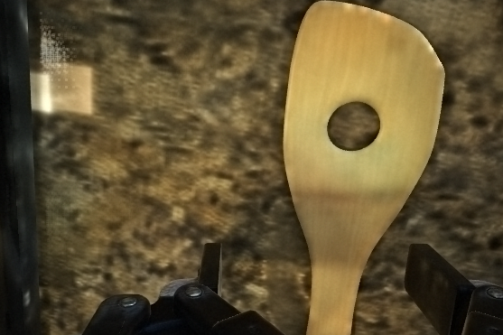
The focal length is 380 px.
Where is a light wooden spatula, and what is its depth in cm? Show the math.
Position in the image: (364, 198)
Edge pixels: (285, 169), (414, 187)
Apparent span = sqrt((414 - 285)^2 + (187 - 169)^2) = 130 px
Physical span: about 5.5 cm
Distance from the camera = focal length * physical span / apparent span = 380 * 5.5 / 130 = 16.1 cm
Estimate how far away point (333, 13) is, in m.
0.135
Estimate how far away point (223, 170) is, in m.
0.163
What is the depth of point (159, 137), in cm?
15.8
